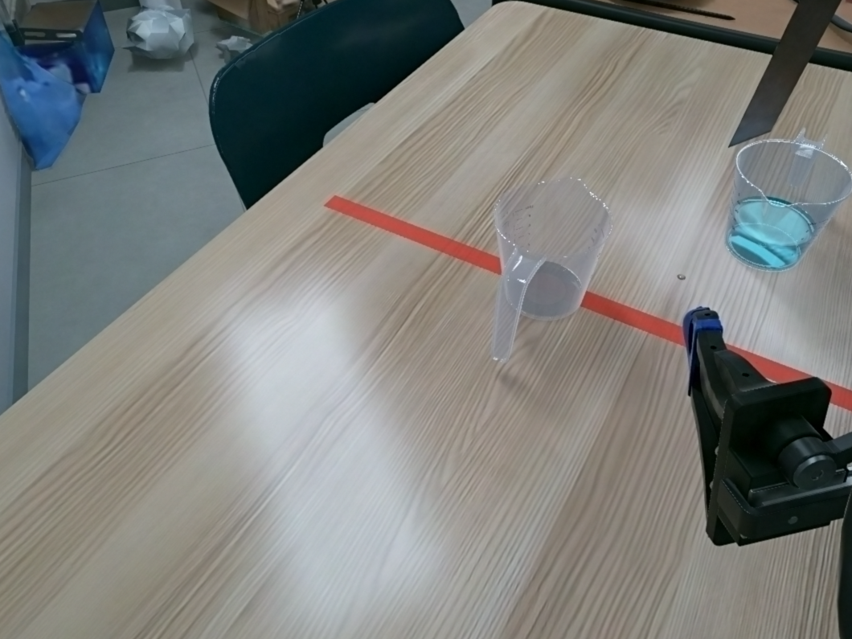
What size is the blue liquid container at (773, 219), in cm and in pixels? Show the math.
Physical size ≈ 12.8 cm
Edges: (732, 255), (818, 142)
Size in pixels = √((818 − 732)² + (255 − 142)²) = 142 px
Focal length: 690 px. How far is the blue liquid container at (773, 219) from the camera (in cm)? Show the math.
Depth = focal length × physical size ÷ size in pixels = 690 × 12.8 ÷ 142 = 62.2 cm
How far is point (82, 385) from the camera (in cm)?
54.6
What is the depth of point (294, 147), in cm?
83.1
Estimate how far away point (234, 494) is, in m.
0.477
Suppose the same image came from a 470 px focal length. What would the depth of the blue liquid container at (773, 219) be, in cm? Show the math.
Depth = focal length × physical size ÷ size in pixels = 470 × 12.8 ÷ 142 = 42.4 cm
